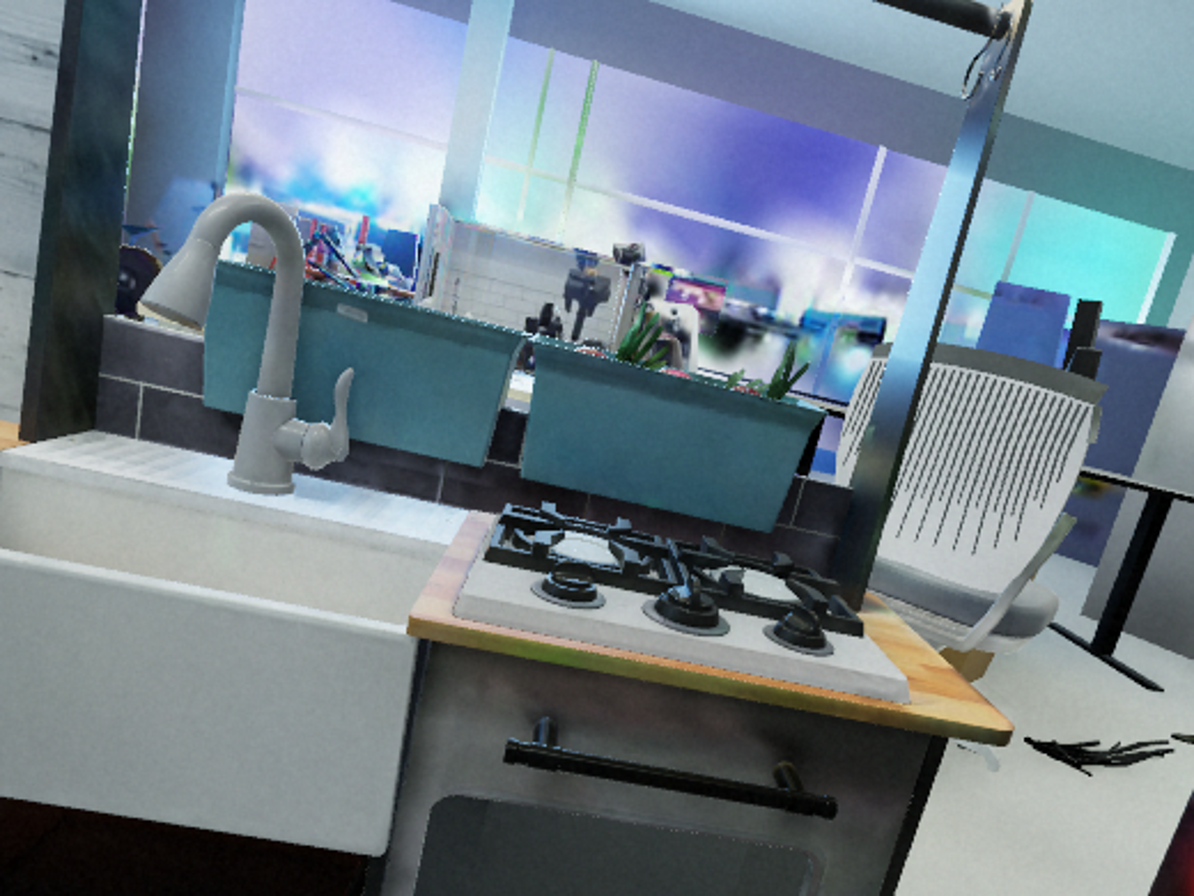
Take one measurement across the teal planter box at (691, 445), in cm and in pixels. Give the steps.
Actual span: about 23.9 cm
Edge pixels: (530, 406), (796, 471)
Span in the image = sqrt((796 - 530)^2 + (471 - 406)^2) = 274 px
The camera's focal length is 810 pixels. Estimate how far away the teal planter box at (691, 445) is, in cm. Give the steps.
Distance = focal length * actual span / span in the image = 810 * 23.9 / 274 = 70.7 cm
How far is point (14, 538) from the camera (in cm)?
59.9
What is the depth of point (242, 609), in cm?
46.2
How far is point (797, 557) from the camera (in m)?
0.778
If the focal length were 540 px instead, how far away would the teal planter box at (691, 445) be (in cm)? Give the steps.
Distance = focal length * actual span / span in the image = 540 * 23.9 / 274 = 47.1 cm
